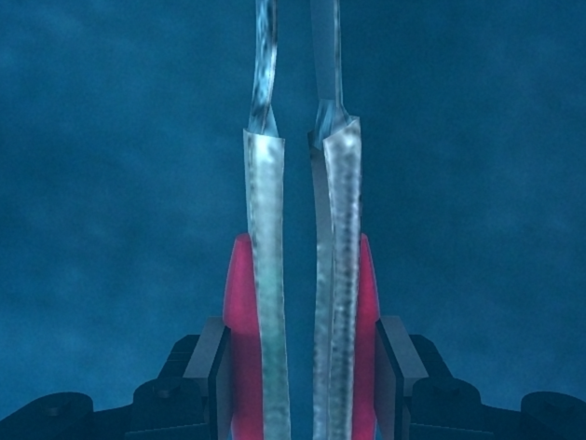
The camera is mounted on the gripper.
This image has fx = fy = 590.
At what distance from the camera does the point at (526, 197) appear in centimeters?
19.7 cm

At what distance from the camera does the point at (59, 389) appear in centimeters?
21.1 cm

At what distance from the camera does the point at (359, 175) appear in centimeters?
13.3 cm

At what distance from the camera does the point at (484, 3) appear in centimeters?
18.4 cm

